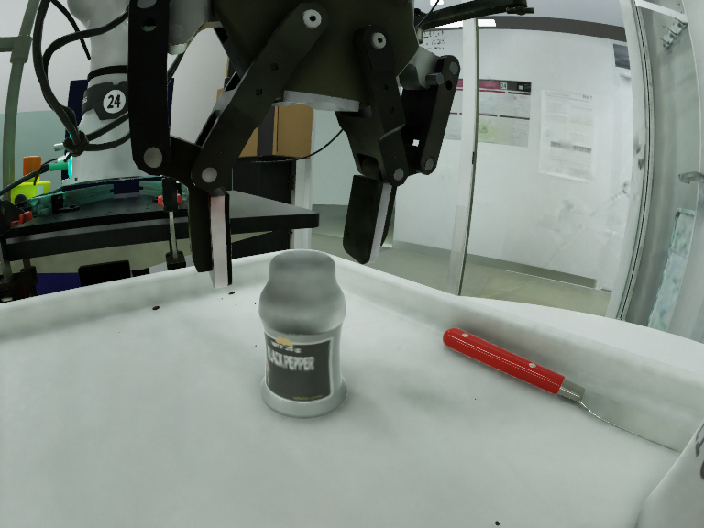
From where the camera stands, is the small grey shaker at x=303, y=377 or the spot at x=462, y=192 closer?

small grey shaker at x=303, y=377

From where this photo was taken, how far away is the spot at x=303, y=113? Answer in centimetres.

186

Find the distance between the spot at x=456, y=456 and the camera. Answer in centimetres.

11

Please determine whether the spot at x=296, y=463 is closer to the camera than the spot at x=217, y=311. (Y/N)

Y.

